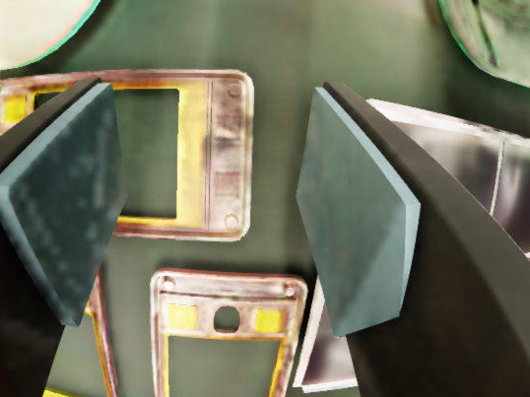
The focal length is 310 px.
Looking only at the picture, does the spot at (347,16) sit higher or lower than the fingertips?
Higher.

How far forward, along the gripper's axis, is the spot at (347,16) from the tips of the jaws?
41 millimetres.

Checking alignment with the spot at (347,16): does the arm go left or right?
Right.

